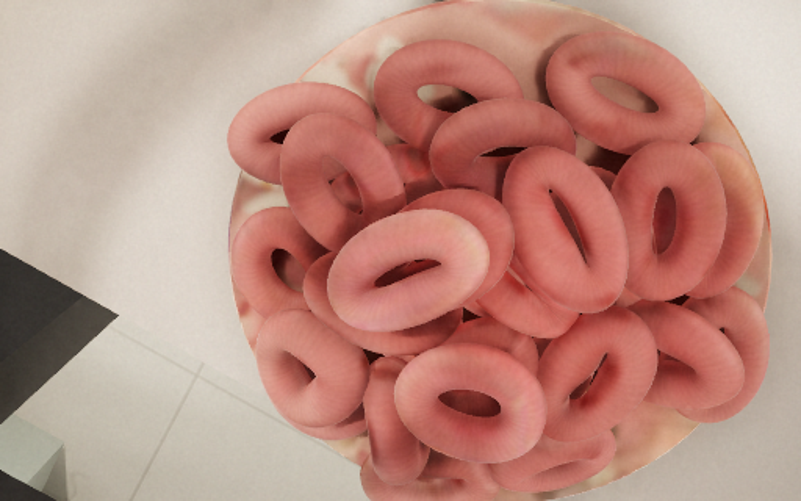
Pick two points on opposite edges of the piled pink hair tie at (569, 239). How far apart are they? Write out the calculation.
Real size ≈ 2.7 cm
Opposite edges: (546, 145), (587, 312)
Apparent size = √((587 − 546)² + (312 − 145)²) = 172 px
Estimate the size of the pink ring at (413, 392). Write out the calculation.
Real size ≈ 2.6 cm
Opposite edges: (399, 377), (544, 425)
Apparent size = √((544 − 399)² + (425 − 377)²) = 153 px
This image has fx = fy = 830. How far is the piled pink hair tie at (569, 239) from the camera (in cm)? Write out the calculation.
Depth = focal length × real size / apparent size = 830 × 2.7 / 172 = 13.0 cm
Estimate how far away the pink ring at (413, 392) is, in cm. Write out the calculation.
Depth = focal length × real size / apparent size = 830 × 2.6 / 153 = 14.1 cm
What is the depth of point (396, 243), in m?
0.126
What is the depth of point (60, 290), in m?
0.288
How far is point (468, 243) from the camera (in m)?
0.124
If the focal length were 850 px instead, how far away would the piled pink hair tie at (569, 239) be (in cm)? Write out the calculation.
Depth = focal length × real size / apparent size = 850 × 2.7 / 172 = 13.3 cm
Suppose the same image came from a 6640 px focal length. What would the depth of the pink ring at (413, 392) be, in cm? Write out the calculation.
Depth = focal length × real size / apparent size = 6640 × 2.6 / 153 = 112.8 cm
